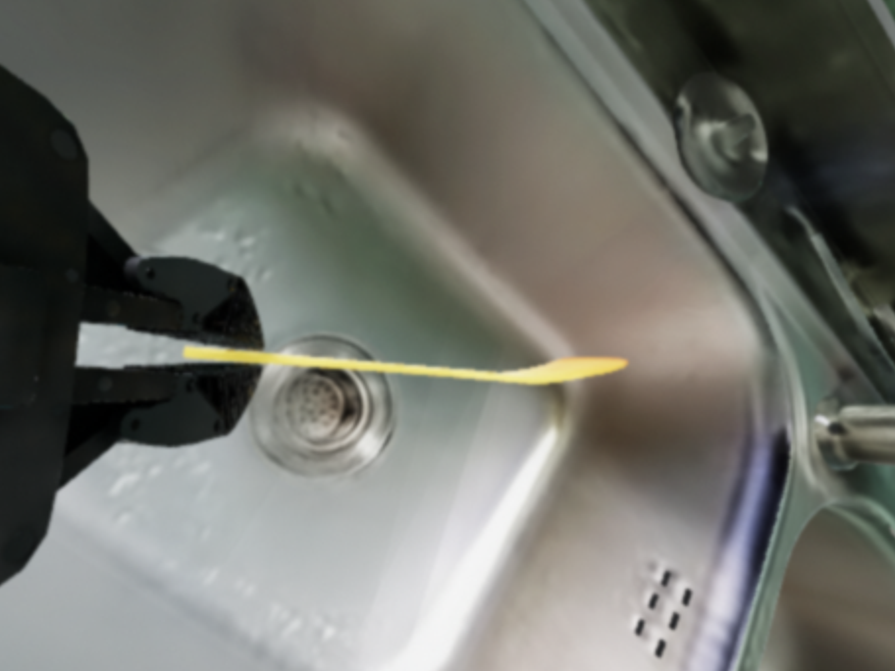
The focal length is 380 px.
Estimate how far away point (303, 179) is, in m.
0.296
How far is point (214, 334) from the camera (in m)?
0.136
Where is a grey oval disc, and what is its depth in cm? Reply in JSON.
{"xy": [725, 120], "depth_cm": 22.1}
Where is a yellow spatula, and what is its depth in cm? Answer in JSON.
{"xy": [585, 369], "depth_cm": 26.9}
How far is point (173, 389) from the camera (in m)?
0.116
